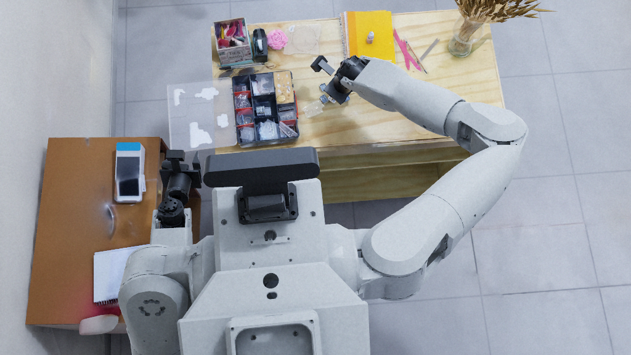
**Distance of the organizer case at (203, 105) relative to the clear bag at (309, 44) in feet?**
1.3 ft

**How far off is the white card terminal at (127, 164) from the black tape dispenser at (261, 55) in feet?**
1.8 ft

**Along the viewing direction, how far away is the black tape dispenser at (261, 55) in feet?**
5.9 ft

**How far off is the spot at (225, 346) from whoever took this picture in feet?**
2.7 ft

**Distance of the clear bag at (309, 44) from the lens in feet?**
6.1 ft

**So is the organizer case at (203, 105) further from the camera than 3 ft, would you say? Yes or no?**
Yes

